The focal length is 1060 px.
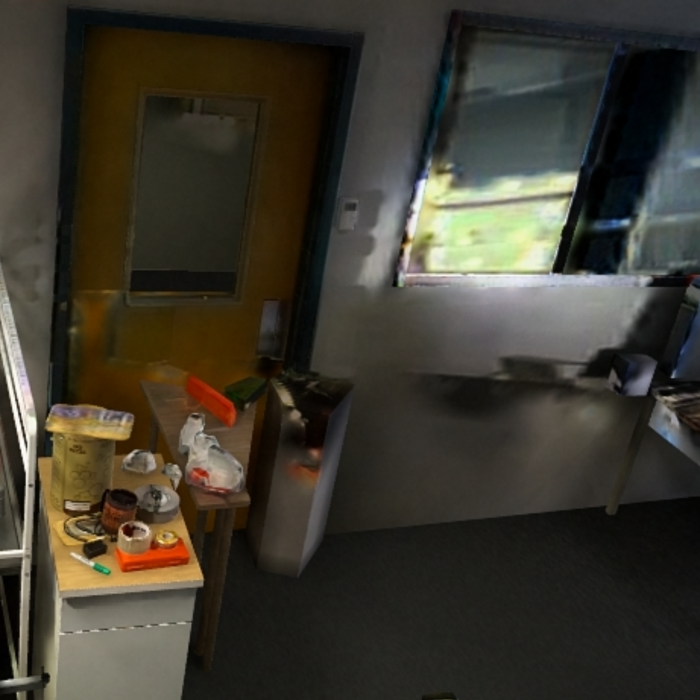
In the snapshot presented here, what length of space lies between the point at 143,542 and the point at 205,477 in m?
0.52

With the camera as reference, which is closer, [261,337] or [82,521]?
[82,521]

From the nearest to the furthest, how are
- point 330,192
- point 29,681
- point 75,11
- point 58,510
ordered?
point 29,681 → point 58,510 → point 75,11 → point 330,192

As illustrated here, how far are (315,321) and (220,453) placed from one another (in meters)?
0.93

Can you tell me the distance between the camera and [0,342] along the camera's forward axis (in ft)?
11.08

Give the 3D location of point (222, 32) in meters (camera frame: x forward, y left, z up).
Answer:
(3.558, 0.424, 1.053)

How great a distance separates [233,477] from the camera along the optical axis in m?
3.45

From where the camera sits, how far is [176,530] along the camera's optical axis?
3.14 metres

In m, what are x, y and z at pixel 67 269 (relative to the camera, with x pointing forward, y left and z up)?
(3.729, 0.994, 0.283)

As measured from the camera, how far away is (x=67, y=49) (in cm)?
338.8

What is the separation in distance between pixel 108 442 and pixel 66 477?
16.2 centimetres

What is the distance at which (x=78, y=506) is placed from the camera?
3094 mm

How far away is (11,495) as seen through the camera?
3.12 m

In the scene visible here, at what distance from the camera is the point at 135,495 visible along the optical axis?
10.044 ft

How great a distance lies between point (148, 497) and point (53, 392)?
91.3 centimetres

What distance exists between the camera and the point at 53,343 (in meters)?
3.84

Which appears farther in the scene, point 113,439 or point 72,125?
point 72,125
